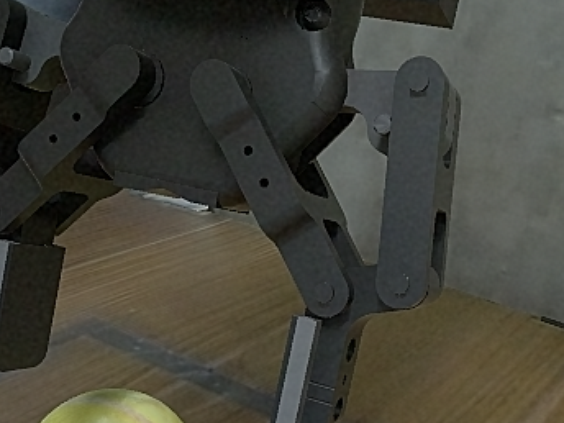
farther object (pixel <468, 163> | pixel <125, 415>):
pixel <468, 163>
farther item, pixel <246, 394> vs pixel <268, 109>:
pixel <246, 394>
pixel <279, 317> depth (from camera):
0.521 metres
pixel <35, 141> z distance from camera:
0.216 metres
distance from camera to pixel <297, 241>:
0.190 metres
